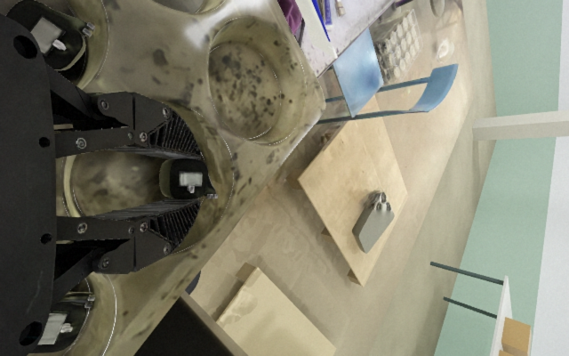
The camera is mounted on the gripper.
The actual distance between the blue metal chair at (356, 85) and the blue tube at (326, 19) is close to 66 cm.
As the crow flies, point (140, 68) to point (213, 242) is 13 cm.
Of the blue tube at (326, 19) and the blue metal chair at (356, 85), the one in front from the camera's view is the blue tube.
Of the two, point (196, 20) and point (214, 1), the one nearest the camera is point (196, 20).
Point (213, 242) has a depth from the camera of 20 cm.
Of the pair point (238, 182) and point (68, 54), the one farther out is point (238, 182).
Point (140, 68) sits 16 cm from the camera.
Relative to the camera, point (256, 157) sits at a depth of 22 cm.
